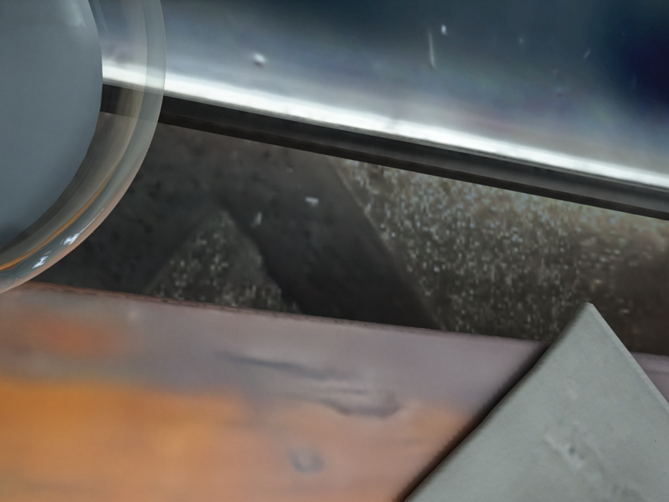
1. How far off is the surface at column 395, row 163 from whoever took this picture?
Maybe 0.637 m.
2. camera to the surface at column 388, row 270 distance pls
1.131 m or so.
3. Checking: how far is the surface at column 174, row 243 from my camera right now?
Somewhere near 1.016 m.
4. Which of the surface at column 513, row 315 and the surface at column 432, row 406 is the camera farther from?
The surface at column 513, row 315.
